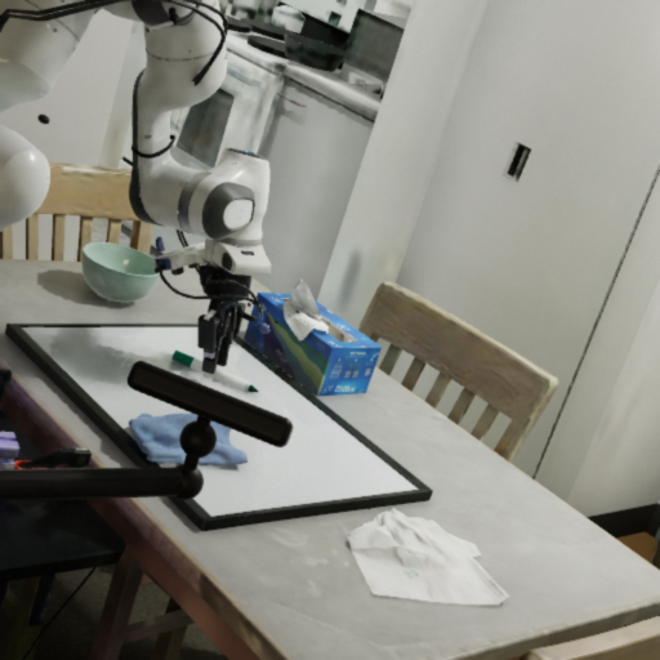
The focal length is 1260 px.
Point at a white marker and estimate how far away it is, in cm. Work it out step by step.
Location: (242, 383)
Edge pixels: (192, 362), (257, 391)
Apparent size = √((257 − 192)² + (391 − 362)²) = 71 px
Physical size ≈ 11.8 cm
Distance from the camera = focal length × physical size / apparent size = 1260 × 11.8 / 71 = 209.4 cm
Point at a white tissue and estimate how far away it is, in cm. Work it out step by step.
Location: (299, 291)
Edge pixels: (285, 320), (316, 305)
Apparent size = √((316 − 285)² + (320 − 305)²) = 34 px
Physical size ≈ 6.0 cm
Distance from the camera = focal length × physical size / apparent size = 1260 × 6.0 / 34 = 222.4 cm
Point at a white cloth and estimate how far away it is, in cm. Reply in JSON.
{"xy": [407, 558], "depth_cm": 170.4}
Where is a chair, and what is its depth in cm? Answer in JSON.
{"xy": [410, 315], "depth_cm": 241.0}
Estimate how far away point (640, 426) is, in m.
3.633
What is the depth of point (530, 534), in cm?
191.6
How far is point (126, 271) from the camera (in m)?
2.354
